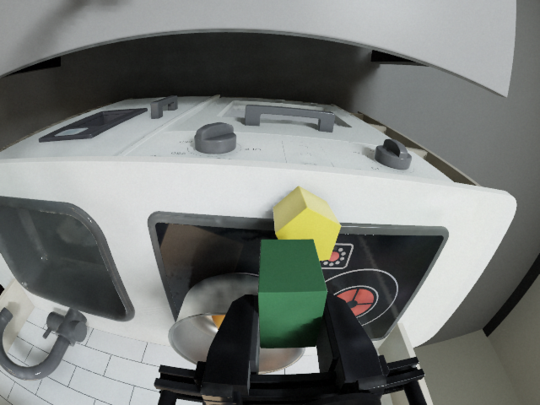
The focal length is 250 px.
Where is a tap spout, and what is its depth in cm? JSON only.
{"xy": [41, 367], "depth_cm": 17.7}
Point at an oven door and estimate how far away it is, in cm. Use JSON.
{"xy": [312, 125], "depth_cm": 35.6}
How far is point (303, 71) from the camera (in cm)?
62.0
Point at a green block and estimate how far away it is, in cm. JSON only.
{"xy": [298, 278], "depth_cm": 9.6}
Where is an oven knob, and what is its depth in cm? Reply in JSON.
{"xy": [222, 136], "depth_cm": 21.8}
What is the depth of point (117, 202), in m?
0.18
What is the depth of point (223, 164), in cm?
17.1
